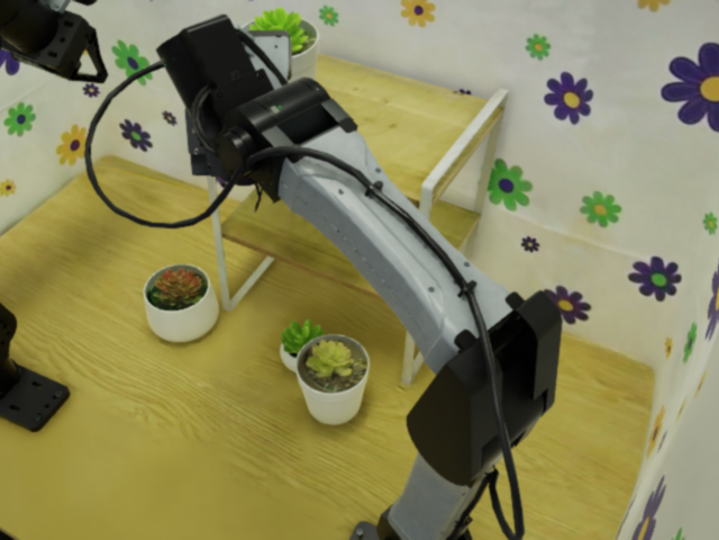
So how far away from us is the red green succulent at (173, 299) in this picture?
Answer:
The distance between the lens and the red green succulent at (173, 299) is 40.2 inches.
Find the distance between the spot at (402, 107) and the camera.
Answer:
The distance from the camera to the spot at (402, 107) is 34.5 inches.
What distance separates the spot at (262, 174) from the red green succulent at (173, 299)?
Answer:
A string stretched from the spot at (262, 174) to the red green succulent at (173, 299) would measure 20.8 inches.
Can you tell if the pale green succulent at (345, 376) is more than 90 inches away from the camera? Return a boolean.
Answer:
false
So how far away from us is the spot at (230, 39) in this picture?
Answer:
In camera coordinates, the spot at (230, 39) has a depth of 22.2 inches.
